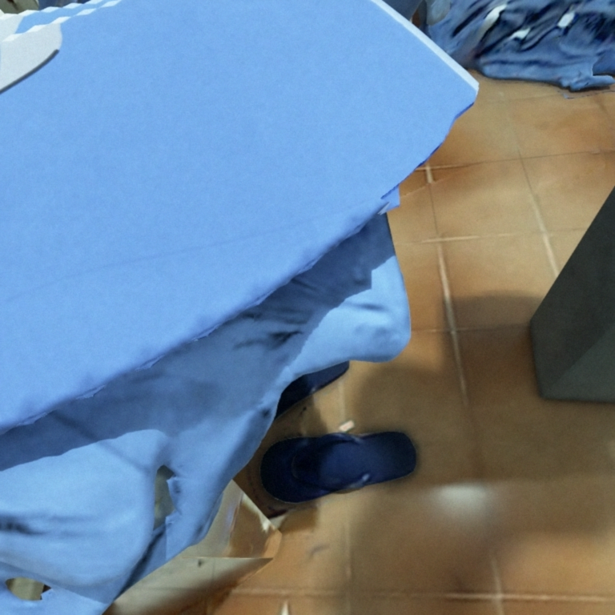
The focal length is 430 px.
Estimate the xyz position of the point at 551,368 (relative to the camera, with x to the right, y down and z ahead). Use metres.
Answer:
(0.371, 0.093, 0.661)

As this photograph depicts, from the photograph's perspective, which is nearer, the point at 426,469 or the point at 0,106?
the point at 0,106

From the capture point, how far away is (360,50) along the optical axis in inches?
9.95

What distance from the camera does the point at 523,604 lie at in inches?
22.95

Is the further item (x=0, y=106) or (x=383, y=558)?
(x=383, y=558)

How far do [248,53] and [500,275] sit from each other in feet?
2.291

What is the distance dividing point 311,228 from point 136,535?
167 millimetres

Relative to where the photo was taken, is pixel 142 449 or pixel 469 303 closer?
pixel 142 449

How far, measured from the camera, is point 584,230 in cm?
84.7

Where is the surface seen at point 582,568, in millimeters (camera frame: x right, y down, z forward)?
(374, 356, 592)

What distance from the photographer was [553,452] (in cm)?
66.6

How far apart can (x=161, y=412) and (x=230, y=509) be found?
218 mm

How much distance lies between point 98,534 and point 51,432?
0.052 meters

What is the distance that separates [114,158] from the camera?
0.762ft

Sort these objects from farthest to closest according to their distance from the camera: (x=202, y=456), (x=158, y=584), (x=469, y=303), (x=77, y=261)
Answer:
(x=469, y=303) > (x=158, y=584) > (x=202, y=456) > (x=77, y=261)

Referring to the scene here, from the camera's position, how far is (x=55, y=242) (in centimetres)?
21.0

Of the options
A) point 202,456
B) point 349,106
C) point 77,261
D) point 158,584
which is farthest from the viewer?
point 158,584

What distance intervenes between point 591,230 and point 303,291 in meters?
0.477

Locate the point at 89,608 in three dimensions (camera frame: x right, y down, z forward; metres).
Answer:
(-0.136, 0.187, 0.270)

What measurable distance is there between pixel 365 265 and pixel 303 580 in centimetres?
57.4

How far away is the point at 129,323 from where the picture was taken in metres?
0.182

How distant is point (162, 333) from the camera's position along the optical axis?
17.7 centimetres

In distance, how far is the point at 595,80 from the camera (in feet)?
3.297
